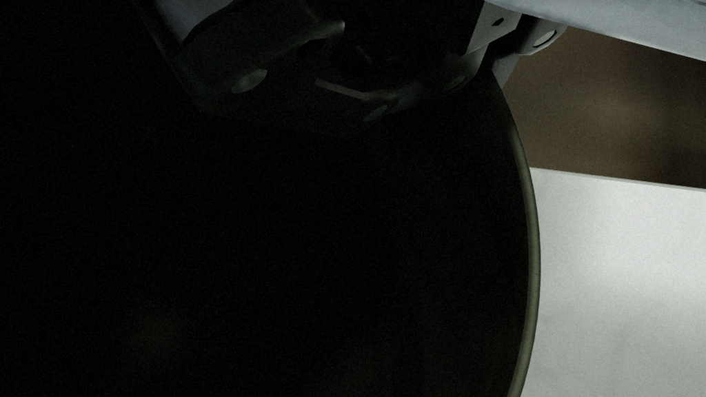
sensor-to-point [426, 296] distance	34.9 cm
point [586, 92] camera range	145.1 cm
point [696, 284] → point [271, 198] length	13.2 cm
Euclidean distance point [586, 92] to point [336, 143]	111.9 cm
